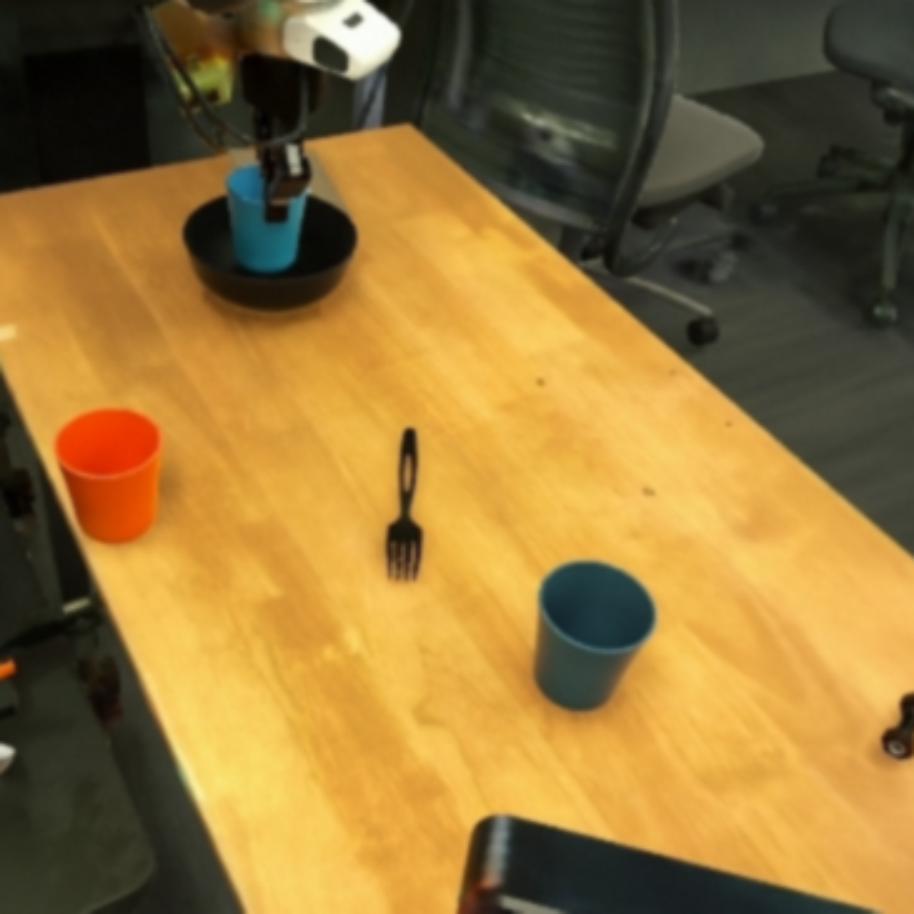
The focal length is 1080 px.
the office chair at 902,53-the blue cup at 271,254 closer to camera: the blue cup
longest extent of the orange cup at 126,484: 10.2 centimeters
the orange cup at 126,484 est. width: 6.7 centimeters
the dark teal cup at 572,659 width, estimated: 7.5 centimeters
